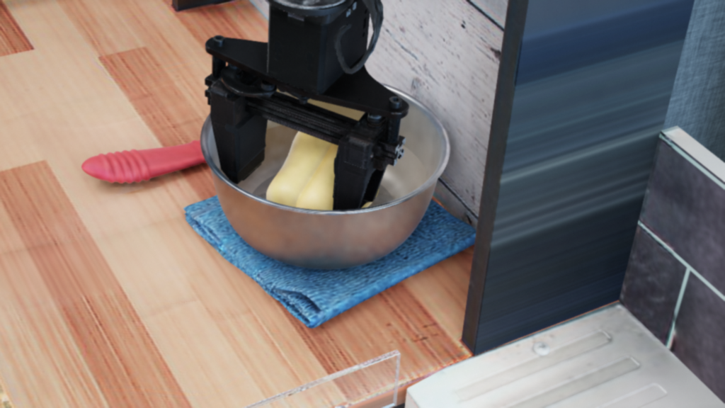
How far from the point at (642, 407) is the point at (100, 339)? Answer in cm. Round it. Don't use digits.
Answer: Twenty-four centimetres.
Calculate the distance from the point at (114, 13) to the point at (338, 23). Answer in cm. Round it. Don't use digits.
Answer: Twenty-nine centimetres.
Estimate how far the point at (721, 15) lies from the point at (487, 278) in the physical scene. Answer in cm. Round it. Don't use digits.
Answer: Eighty-four centimetres.
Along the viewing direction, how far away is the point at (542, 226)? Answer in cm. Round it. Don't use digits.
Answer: Fifty-three centimetres.
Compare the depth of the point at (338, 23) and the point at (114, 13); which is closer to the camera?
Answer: The point at (338, 23).
